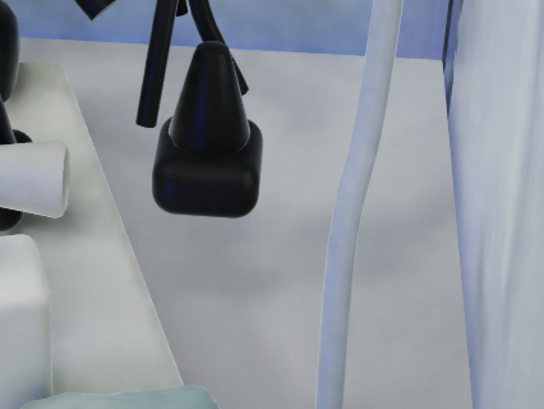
- What's the front-to-back distance from the spot at (511, 203) to the spot at (14, 65), relative to the camera? (in cm)
- 8.3 centimetres
- For this image, determine the depth of the spot at (494, 311). (in cm)
- 38.4 centimetres
- Work out how far the spot at (22, 341) is from the camera's viewpoint. (in cm)
- 31.3 centimetres
- depth of the spot at (464, 165)
(in cm)
- 47.8 centimetres
- Is the spot at (373, 219) more distant from the camera than 30 centimetres?
- Yes
